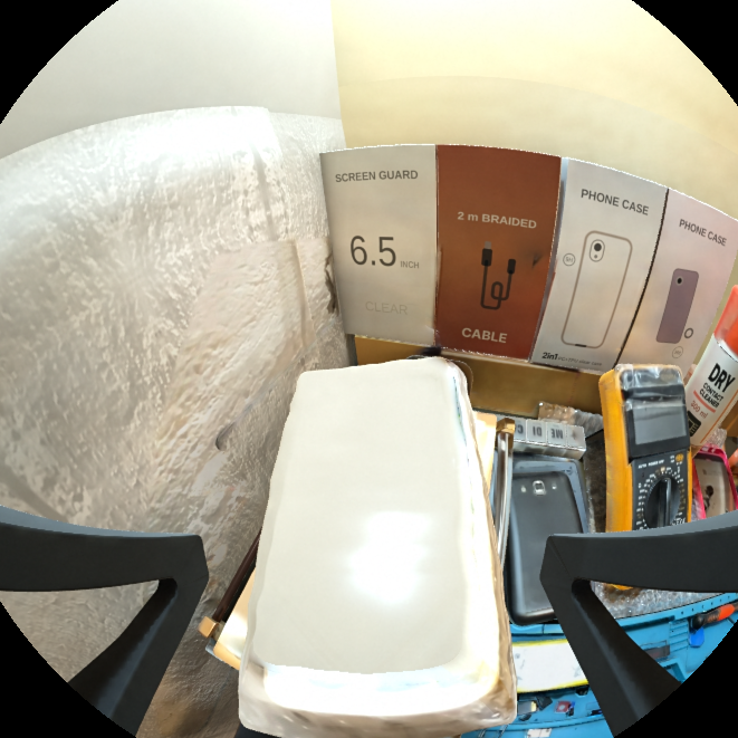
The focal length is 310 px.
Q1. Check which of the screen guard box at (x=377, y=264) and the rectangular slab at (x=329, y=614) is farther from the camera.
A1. screen guard box

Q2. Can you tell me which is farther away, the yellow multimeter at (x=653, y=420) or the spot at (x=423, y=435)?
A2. yellow multimeter at (x=653, y=420)

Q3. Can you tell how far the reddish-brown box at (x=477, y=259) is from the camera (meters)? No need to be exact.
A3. 0.23

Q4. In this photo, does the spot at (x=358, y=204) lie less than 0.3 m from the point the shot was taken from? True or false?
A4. true

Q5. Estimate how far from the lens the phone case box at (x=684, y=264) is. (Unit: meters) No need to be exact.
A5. 0.15

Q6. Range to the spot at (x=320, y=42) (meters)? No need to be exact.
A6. 0.16

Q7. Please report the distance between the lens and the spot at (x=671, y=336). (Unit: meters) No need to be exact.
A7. 0.19

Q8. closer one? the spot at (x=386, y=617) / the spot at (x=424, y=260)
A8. spot at (x=386, y=617)

